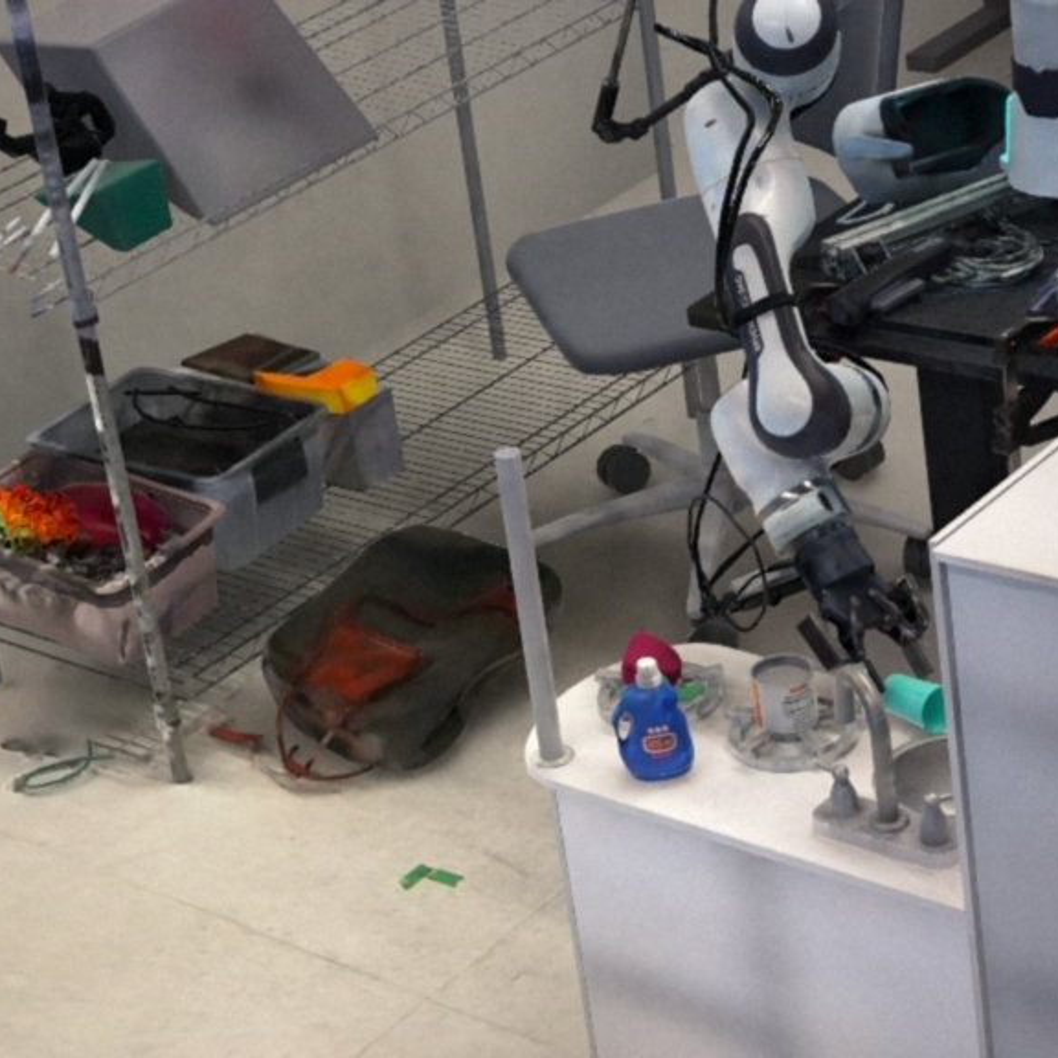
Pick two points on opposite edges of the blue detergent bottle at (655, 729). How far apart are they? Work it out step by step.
Real size ≈ 7.4 cm
Edge pixels: (617, 739), (686, 722)
Size in pixels = √((686 − 617)² + (739 − 722)²) = 71 px
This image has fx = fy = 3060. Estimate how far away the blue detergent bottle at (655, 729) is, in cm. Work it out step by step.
Depth = focal length × real size ÷ size in pixels = 3060 × 7.4 ÷ 71 = 318.9 cm
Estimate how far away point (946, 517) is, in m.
3.321
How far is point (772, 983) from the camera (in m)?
3.035
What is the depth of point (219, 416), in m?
4.540
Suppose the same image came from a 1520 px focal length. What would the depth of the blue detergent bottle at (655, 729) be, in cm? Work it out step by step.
Depth = focal length × real size ÷ size in pixels = 1520 × 7.4 ÷ 71 = 158.4 cm
